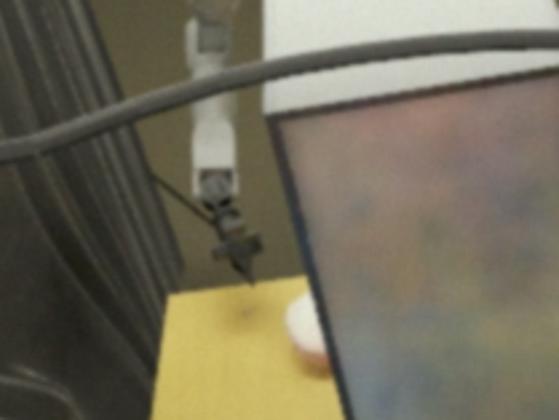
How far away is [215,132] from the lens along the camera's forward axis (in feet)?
7.76

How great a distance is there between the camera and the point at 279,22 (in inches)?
59.16

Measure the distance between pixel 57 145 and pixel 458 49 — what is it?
0.954ft

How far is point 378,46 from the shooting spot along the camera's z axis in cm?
79.9

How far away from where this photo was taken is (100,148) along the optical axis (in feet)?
9.40

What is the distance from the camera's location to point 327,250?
148.4cm

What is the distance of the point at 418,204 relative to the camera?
4.711ft

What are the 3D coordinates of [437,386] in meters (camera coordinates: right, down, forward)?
(0.242, 0.271, 1.660)

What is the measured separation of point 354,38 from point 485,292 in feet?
1.34

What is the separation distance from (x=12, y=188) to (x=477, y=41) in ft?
5.38

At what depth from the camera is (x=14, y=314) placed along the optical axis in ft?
7.51

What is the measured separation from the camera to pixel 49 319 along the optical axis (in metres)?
2.39

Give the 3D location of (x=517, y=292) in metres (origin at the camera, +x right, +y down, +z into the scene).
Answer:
(0.341, 0.119, 1.539)

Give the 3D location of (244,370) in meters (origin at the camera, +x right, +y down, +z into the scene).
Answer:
(-0.069, 0.333, 2.292)

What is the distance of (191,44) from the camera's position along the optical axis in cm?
251.4
